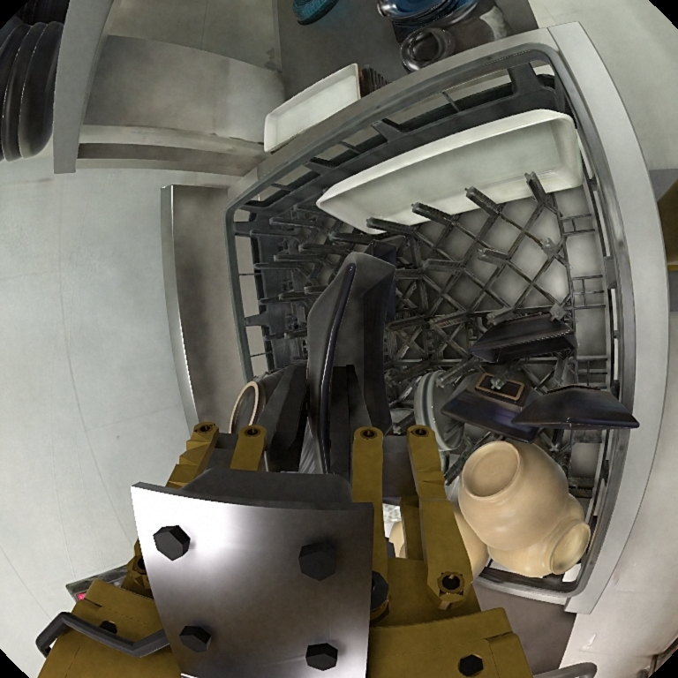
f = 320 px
[request] Tell me the distance from the viewpoint to the dark grey dishwasher rack at pixel [532, 97]. (Unit: cm) Number only.
[reply] 19.5
[request] Tell me the distance from the viewpoint to the small black rectangular dish at pixel [518, 338]. (Unit: cm) Number only.
[reply] 22.1
[request] Tell me the distance from the viewpoint to the cream bowl at pixel [495, 485]. (Unit: cm) Number only.
[reply] 20.6
[request] Tell me the distance from the viewpoint to the spot at [496, 564]. (Unit: cm) Number only.
[reply] 33.3
[request] Tell me the distance from the viewpoint to the spot at [478, 131]. (Unit: cm) Number only.
[reply] 18.4
[request] Tell me the distance from the viewpoint to the spot at [253, 202]. (Unit: cm) Number only.
[reply] 44.7
[request] The spot at [226, 271] and the spot at [403, 581]: which is further from the camera?
[reply] spot at [226, 271]
[request] Is it more than 20 cm from the camera to the spot at [182, 478]? (yes/no)
[reply] No.
